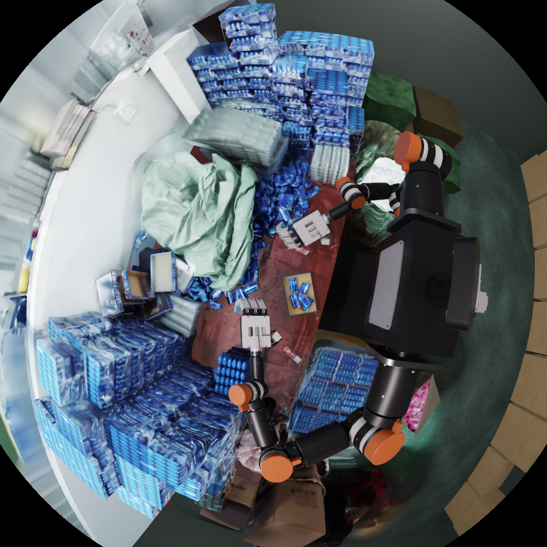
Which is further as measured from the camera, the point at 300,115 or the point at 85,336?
the point at 300,115

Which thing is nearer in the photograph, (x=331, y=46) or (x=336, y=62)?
(x=331, y=46)

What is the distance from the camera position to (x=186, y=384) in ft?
2.551

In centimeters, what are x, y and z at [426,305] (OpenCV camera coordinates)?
(34.5, 7.2, 41.5)

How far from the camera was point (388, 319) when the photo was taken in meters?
0.488

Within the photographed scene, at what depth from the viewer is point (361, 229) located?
4.703ft

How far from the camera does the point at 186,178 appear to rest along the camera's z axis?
0.724 m

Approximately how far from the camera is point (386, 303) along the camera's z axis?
526 mm

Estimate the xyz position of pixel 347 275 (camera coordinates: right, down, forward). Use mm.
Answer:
(452, 15, 1307)

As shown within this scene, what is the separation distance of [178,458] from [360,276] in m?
1.279

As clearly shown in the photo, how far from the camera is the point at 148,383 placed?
689 mm

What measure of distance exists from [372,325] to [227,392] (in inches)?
24.21

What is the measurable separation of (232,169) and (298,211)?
367mm

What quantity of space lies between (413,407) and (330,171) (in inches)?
65.45

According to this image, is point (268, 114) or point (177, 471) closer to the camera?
point (177, 471)

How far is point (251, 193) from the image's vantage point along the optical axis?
2.650ft

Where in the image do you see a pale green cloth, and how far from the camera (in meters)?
(173, 186), 0.722 meters

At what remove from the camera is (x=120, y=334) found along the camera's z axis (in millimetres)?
707
